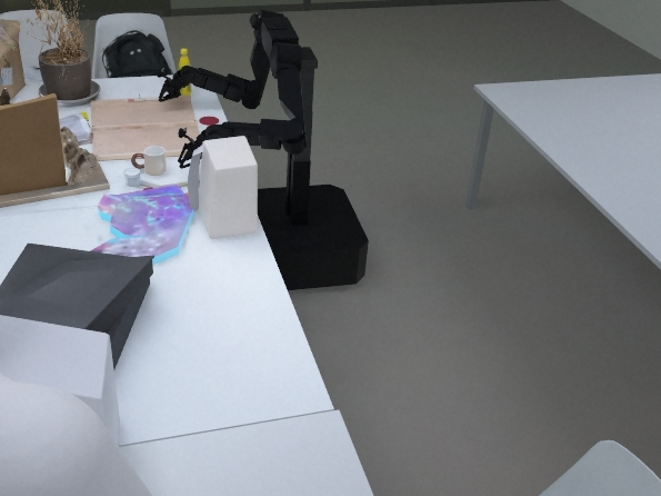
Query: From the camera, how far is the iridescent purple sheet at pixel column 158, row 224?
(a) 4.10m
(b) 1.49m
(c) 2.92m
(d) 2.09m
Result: (c) 2.92m
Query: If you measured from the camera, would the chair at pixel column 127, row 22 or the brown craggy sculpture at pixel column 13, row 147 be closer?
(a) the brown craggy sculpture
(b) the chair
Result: (a) the brown craggy sculpture
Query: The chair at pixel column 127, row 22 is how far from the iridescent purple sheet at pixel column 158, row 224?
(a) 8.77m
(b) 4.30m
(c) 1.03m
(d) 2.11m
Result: (d) 2.11m
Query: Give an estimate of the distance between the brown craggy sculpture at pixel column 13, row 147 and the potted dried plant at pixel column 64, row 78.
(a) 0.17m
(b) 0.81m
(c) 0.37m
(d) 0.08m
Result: (b) 0.81m
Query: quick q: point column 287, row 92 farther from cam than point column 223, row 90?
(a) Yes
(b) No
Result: (b) No
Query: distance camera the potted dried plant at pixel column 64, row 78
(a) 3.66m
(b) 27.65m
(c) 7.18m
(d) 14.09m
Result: (a) 3.66m
